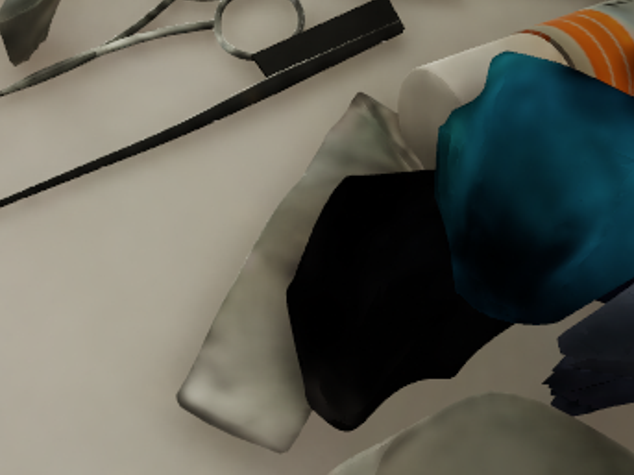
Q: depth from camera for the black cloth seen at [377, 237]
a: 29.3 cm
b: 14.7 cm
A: b
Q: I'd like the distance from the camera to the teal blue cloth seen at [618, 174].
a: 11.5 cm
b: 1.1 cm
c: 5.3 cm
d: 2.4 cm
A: a
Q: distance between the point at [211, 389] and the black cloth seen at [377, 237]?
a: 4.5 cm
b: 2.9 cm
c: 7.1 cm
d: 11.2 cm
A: a
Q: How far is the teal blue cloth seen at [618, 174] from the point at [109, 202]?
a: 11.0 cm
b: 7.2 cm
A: a
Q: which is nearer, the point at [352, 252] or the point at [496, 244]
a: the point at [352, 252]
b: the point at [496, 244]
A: b
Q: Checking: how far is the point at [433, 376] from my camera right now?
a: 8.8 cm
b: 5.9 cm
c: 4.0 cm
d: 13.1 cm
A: d
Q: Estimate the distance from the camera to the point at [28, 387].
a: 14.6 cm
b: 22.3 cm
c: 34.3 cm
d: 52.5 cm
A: a
